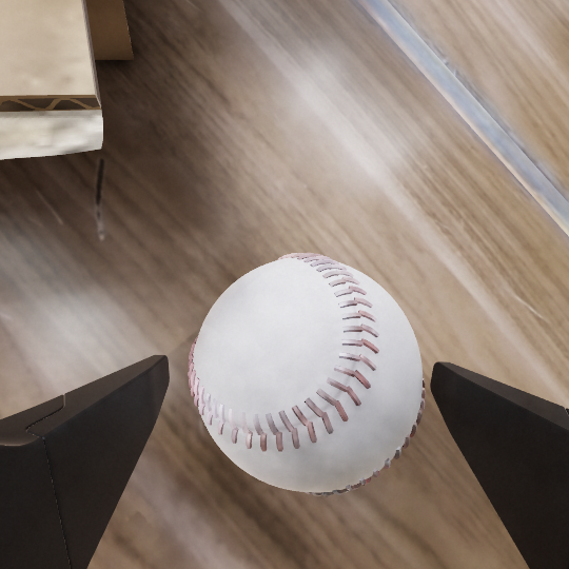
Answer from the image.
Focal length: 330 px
Input: Let me know the depth of the white baseball seen at (313, 384).
Output: 0.074 metres, roughly.
Input: quick check: the spot at (314, 407) or the spot at (440, 83) closer to cam?
Output: The spot at (314, 407), I think.
Input: Quick one: depth of the spot at (535, 253)?
Output: Roughly 0.195 metres from the viewpoint.
Input: Can you tell me whether the spot at (205, 532) or the spot at (464, 203) is closer to the camera?
Output: The closer one is the spot at (205, 532).
Input: Can you measure the spot at (477, 358) to the white baseball seen at (313, 384)?
Output: About 0.135 metres apart.
Input: Let me know the depth of the spot at (554, 525).
Output: About 0.066 metres.
Input: I want to know how far the spot at (477, 358) is from the camera.
Output: Maybe 0.172 metres.
